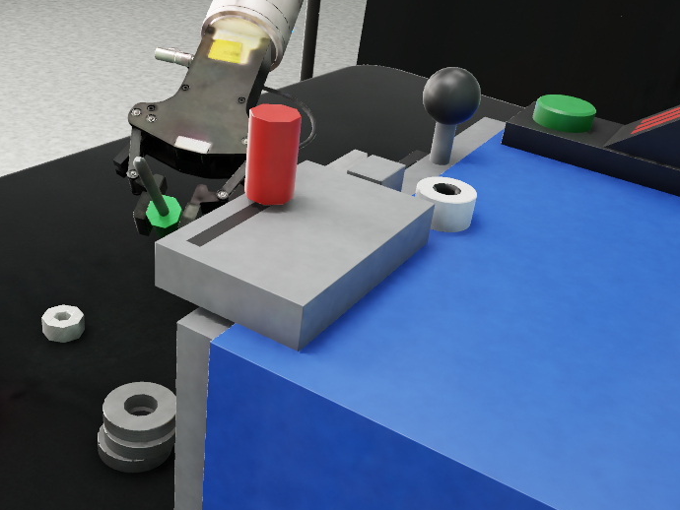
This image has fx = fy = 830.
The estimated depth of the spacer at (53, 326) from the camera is 461 mm.
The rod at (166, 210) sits 454 mm from the camera.
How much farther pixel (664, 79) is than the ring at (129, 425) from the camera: 683 mm.
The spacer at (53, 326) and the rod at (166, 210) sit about 93 mm from each other.
